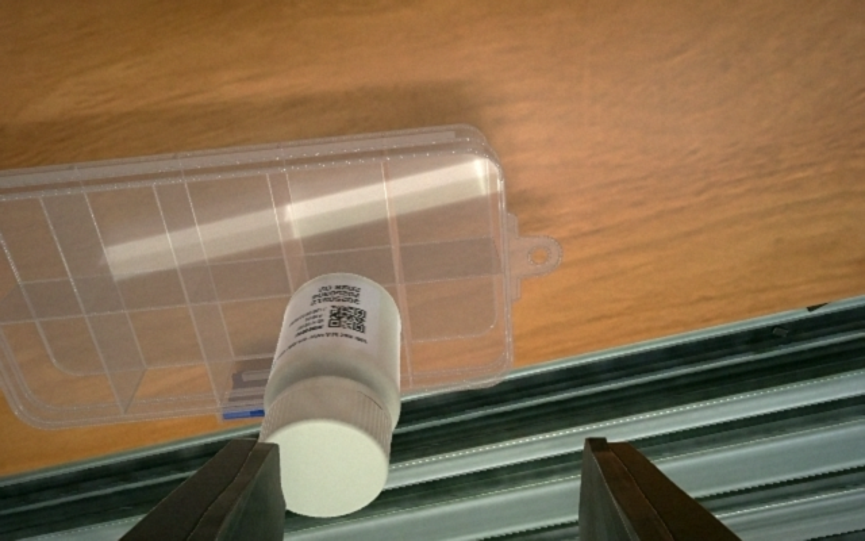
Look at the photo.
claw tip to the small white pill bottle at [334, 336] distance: 58 millimeters
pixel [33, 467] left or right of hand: left
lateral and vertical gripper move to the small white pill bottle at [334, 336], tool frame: left: 19 millimeters, down: 13 millimeters
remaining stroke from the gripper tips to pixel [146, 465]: 117 millimeters
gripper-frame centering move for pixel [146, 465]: left: 96 millimeters, down: 110 millimeters
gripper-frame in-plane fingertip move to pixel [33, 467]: left: 121 millimeters, down: 92 millimeters
